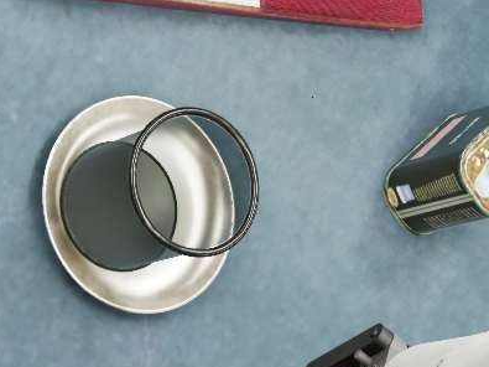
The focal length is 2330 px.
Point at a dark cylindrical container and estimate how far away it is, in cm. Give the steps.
Position in the image: (185, 185)
Edge pixels: (59, 207), (257, 170)
Size in the image = √((257 − 59)² + (207 − 170)²) = 201 px
Physical size ≈ 13.0 cm
Distance = focal length × physical size ÷ size in the image = 2330 × 13.0 ÷ 201 = 150.7 cm
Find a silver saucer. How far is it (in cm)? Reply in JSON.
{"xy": [177, 285], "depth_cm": 149.8}
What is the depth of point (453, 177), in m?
1.529
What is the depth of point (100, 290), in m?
1.469
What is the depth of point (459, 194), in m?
1.530
